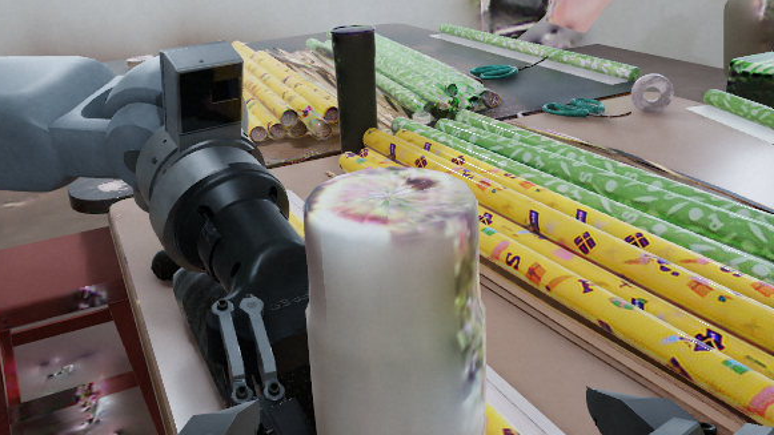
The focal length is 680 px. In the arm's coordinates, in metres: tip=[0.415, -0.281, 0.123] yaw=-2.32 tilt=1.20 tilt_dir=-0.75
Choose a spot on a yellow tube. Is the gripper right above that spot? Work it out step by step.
Yellow tube: at (753, 325)
Going straight down, the gripper lands: below the picture
Gap right in the picture: about 0.254 m
Gap up in the picture: about 0.232 m
Picture right, in the arm's axes = (cos(yaw), sin(yaw)) = (cos(-2.32), sin(-2.32)) = (-0.681, -0.732)
Picture up, in the arm's axes = (-sin(yaw), cos(yaw)) = (0.732, -0.681)
Move = gap right * picture right + gap up * picture up = 0.254 * (-0.681, -0.732) + 0.232 * (0.732, -0.681) = (-0.003, -0.344) m
New position = tip + move = (0.415, -0.281) + (-0.003, -0.344) = (0.412, -0.625) m
Distance to move = sqrt((-0.003)^2 + (-0.344)^2) = 0.344 m
Lined up (within 0.02 m)? 0.344 >= 0.02, so no
